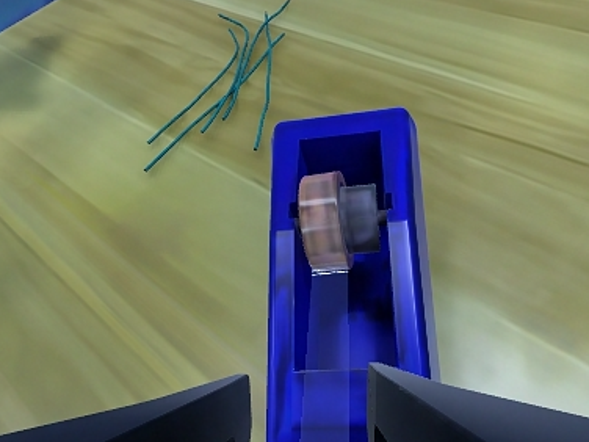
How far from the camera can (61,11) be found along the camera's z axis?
46.8cm

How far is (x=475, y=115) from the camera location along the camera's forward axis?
243 millimetres

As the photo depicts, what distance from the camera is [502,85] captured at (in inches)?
10.01

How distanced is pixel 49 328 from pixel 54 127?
0.18m

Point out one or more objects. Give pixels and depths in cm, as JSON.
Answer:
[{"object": "tape roll", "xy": [331, 224], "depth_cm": 12.8}]

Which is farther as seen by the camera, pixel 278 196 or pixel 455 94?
pixel 455 94

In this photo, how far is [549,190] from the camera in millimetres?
198

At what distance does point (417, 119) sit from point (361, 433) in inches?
7.83

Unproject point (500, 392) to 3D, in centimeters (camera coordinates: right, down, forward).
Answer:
(8.2, 6.8, 14.5)

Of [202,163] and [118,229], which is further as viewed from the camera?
[202,163]

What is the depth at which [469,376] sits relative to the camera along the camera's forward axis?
0.15 metres

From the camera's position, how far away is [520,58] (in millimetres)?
266

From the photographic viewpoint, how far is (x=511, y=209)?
0.20 metres

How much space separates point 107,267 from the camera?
234 mm

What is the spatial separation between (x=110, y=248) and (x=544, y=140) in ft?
0.83

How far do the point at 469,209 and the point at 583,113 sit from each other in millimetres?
97

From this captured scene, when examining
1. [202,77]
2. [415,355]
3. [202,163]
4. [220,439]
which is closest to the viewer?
[220,439]

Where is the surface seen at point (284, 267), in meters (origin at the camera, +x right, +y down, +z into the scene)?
(-0.003, 0.016, 0.132)
